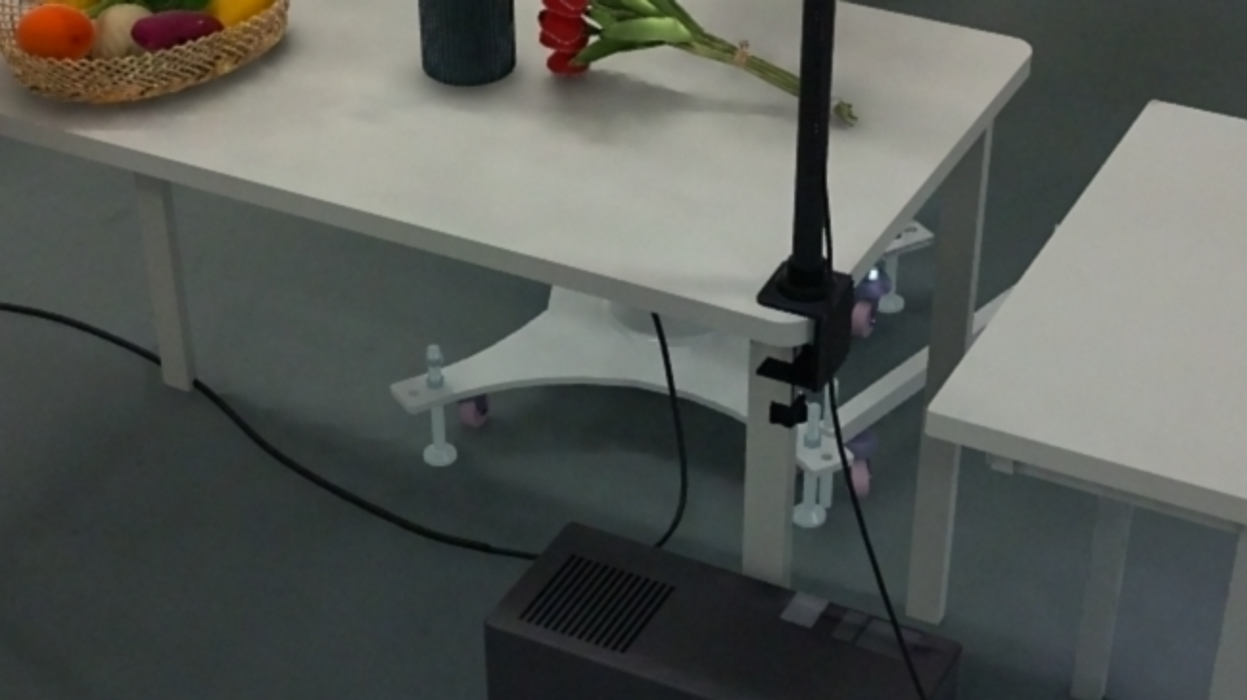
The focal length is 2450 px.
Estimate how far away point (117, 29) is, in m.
2.41
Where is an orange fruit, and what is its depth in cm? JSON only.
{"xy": [45, 29], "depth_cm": 236.7}
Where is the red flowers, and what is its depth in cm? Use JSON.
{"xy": [632, 31], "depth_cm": 235.6}
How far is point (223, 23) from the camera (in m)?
2.48
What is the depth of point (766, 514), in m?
2.31
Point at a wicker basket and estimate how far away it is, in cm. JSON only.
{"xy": [256, 37], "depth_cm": 247.0}
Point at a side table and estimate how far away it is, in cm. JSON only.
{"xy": [1205, 359], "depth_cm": 206.2}
